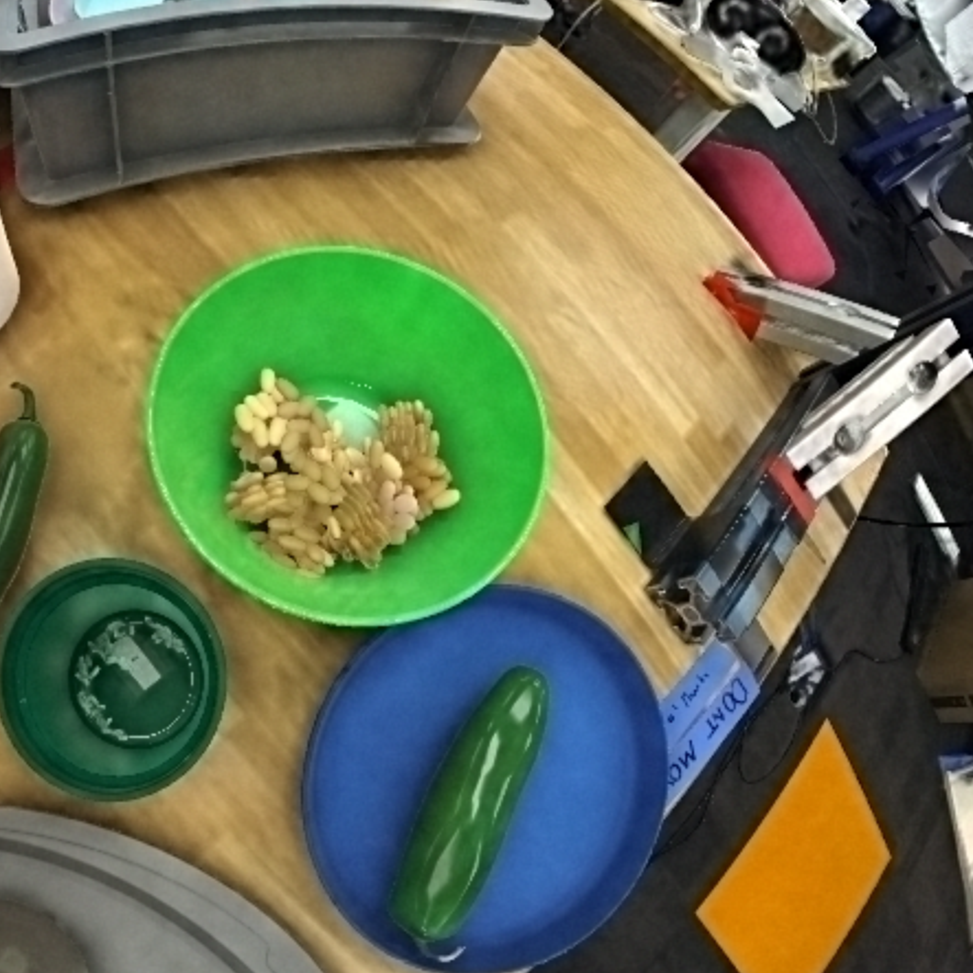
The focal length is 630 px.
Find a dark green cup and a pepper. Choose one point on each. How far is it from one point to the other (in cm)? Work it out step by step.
Dark green cup: at (106, 646), depth ≈ 24.9 cm
Pepper: at (455, 837), depth ≈ 24.0 cm
Difference in the image plane ≈ 16.5 cm
Depth difference = 24.9 − 24.0 = 0.9 cm
Straight-line distance = √(difference in the image plane² + depth difference²) = √(16.5² + 0.9²) = 16.5 cm
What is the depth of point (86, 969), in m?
0.22
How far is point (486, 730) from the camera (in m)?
0.25
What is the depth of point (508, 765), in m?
0.25
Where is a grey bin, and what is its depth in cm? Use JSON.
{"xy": [354, 95], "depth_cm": 28.8}
